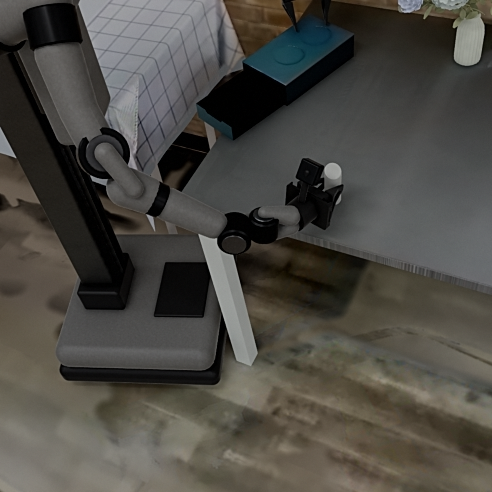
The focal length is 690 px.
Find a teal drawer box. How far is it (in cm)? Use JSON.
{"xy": [271, 64], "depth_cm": 168.8}
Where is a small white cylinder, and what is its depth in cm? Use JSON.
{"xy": [331, 181], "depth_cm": 138.5}
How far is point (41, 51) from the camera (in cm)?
113.5
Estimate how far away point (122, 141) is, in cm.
119.1
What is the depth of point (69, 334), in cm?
202.8
